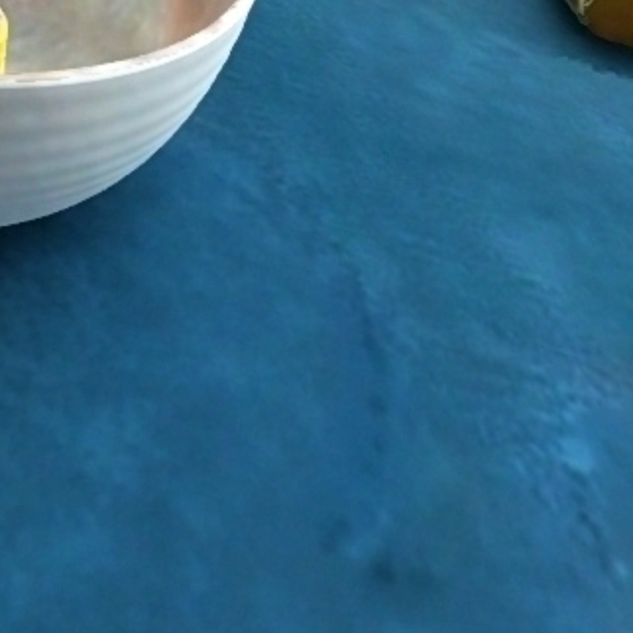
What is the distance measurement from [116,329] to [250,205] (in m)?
0.05

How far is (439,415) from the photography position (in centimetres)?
17.6

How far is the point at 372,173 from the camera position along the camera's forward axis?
21.8 centimetres

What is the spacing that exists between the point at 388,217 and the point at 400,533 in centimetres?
7.9

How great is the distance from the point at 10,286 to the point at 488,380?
98mm

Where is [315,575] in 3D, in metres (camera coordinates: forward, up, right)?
(0.147, -0.039, -0.001)

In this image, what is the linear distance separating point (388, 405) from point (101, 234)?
0.07 meters

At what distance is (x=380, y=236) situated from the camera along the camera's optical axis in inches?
8.01

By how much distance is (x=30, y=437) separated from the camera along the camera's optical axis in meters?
0.14

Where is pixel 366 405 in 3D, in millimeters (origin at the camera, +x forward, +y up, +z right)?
(171, -16, 9)

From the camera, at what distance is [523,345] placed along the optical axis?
0.20 meters

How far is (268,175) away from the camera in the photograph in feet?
0.67

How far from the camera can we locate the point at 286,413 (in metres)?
0.16

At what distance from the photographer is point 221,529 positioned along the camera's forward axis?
0.480ft

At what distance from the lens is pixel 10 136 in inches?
4.64

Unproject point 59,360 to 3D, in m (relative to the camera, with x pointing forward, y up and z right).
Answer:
(0.154, -0.007, -0.046)
